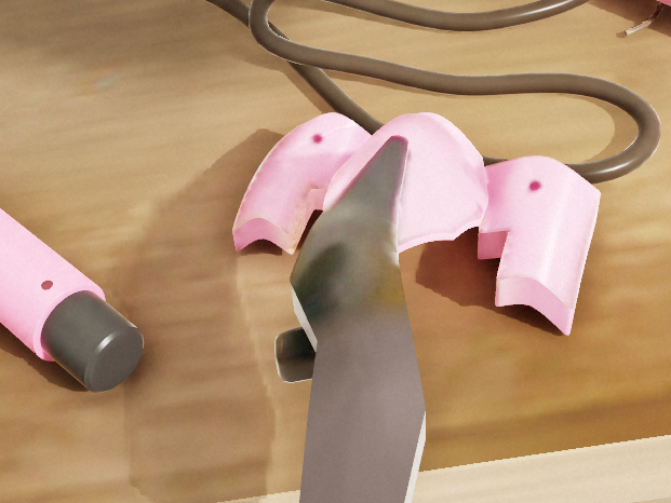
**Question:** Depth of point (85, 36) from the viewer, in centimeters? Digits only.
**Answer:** 29.6

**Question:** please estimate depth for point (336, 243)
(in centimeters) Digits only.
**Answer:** 18.3

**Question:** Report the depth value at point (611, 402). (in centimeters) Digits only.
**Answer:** 21.0

